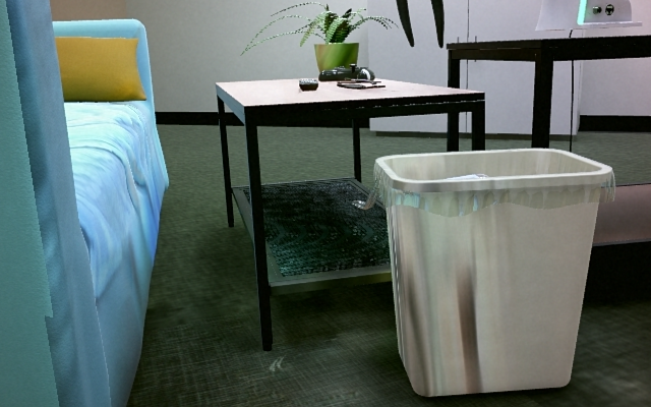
Of the two, the white trash bin @ (515, 290) and the green potted fern @ (346, 54), which one is farther back? Tell me briefly. The green potted fern is farther.
Of the two, point (602, 206) and point (566, 231), which one is farther back? Tell me briefly. Point (602, 206) is farther.
Of the two, point (258, 107) and point (104, 226), which one is farther back? Tell me briefly. Point (258, 107) is farther.
Of the two, point (124, 170) and point (11, 262), which one is farther back? Tell me briefly. Point (124, 170) is farther.
How much distance separates the camera from point (449, 231)? Tell me briefly. It's roughly 35.1 inches from the lens.
Quick check: how far is the green potted fern @ (346, 54) from the white trash bin @ (515, 290)? Tell me briefly. The distance is about 42.0 inches.
